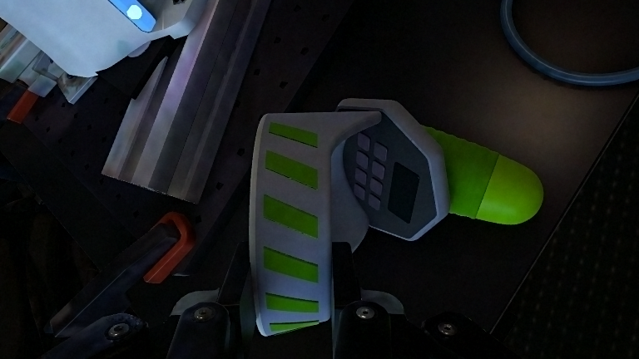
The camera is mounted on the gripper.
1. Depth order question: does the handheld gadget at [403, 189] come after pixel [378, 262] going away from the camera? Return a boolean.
false
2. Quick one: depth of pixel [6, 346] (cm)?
57.4
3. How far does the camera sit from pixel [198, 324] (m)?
0.096
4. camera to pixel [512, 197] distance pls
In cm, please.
16.8
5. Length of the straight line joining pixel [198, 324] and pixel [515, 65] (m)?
0.201
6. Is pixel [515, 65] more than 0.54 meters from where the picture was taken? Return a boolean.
false
